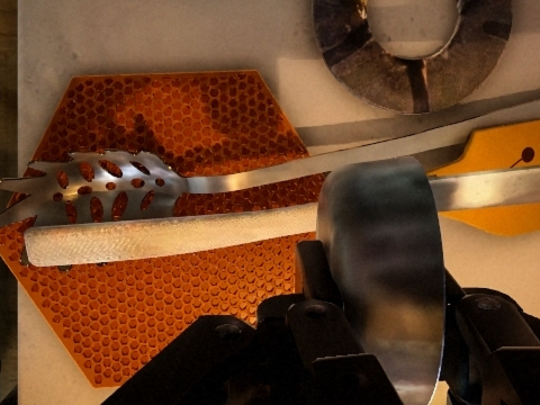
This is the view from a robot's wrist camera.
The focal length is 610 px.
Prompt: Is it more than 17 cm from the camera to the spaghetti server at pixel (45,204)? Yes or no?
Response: yes

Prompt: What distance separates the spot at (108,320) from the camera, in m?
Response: roughly 0.334 m

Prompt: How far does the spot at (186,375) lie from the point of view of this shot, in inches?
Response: roughly 4.1 in

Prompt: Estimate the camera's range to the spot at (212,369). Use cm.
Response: roughly 10.7 cm

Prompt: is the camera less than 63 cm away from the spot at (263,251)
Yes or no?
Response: yes

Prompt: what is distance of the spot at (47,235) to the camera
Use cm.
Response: roughly 28.8 cm

